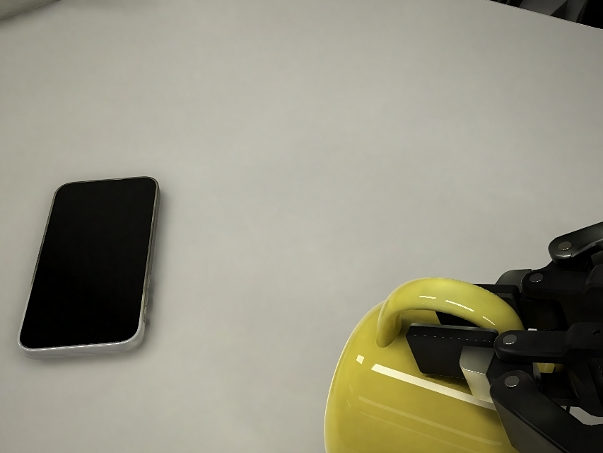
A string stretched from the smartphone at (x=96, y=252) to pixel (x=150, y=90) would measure 7 inches.
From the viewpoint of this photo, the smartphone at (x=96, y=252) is 21 inches away.
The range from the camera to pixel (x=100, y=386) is 19 inches.
